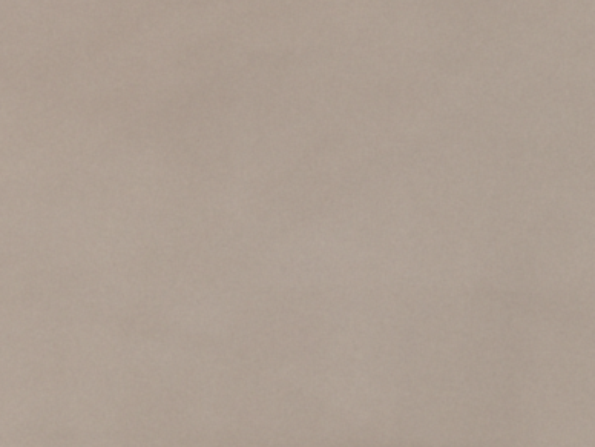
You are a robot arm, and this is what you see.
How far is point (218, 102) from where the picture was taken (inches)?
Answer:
Somewhere near 2.9 in.
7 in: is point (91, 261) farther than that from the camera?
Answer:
nope
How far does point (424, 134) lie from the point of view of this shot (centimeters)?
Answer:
Roughly 7.3 cm from the viewpoint.
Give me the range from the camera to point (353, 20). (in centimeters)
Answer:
7.4 cm or so.
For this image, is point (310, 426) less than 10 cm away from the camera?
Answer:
yep
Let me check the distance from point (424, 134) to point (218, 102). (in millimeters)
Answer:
Around 11 mm, point to point.
